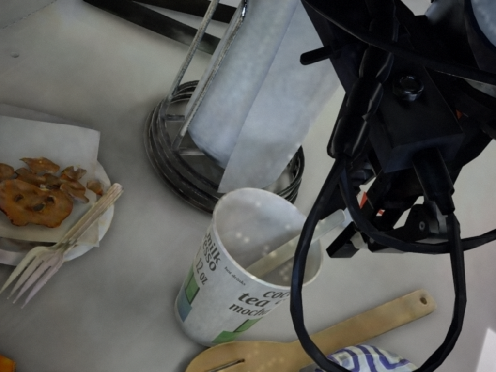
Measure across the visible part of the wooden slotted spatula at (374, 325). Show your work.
True size ≈ 2.5 cm
Edges: (368, 310), (379, 335)
Apparent size = √((379 − 368)² + (335 − 310)²) = 27 px
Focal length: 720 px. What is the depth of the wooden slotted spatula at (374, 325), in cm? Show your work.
Depth = focal length × true size / apparent size = 720 × 2.5 / 27 = 66.7 cm
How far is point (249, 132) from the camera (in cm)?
60.3
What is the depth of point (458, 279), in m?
0.32
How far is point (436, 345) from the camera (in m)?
0.69
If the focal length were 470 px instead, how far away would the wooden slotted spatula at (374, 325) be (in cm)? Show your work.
Depth = focal length × true size / apparent size = 470 × 2.5 / 27 = 43.5 cm
